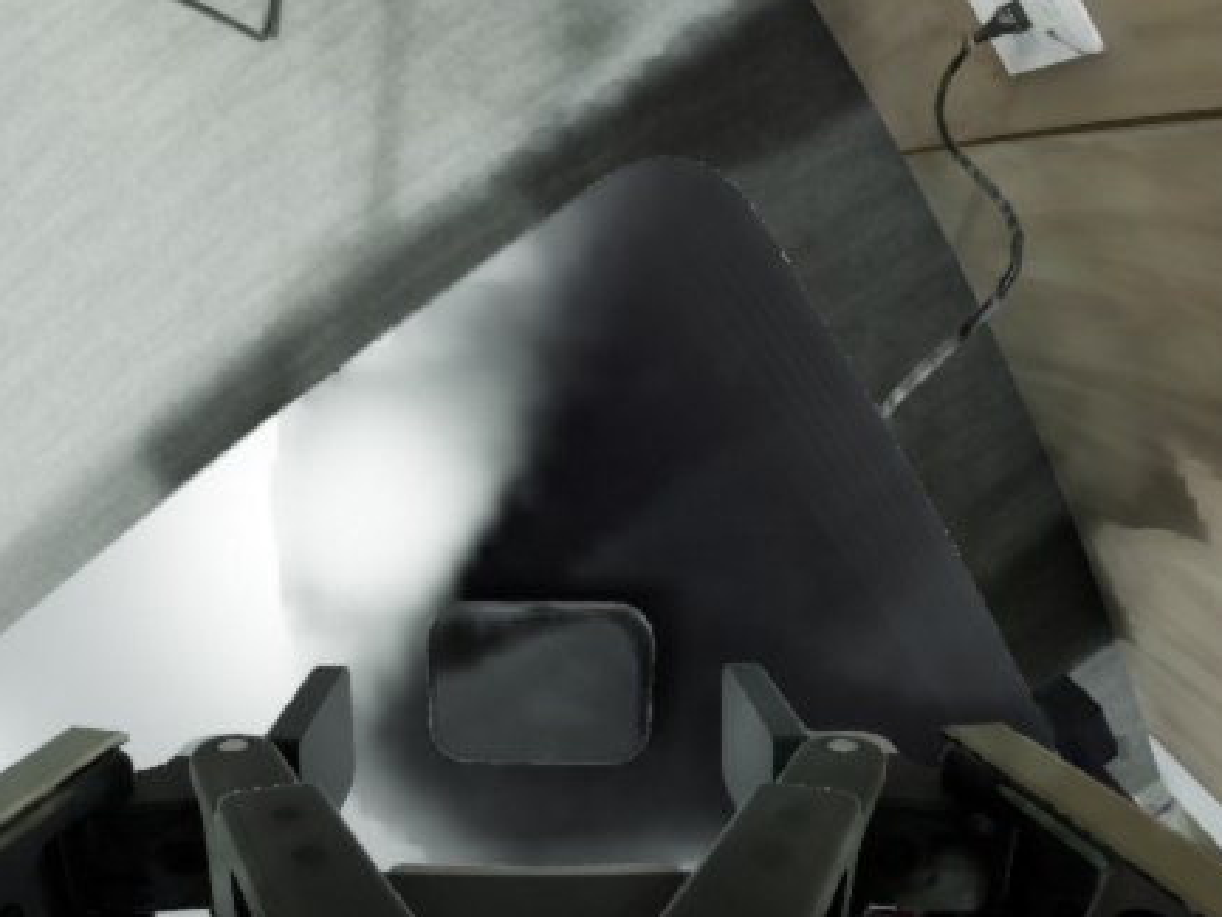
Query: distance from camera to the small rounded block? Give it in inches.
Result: 7 inches
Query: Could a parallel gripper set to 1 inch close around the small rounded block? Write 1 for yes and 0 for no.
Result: 0
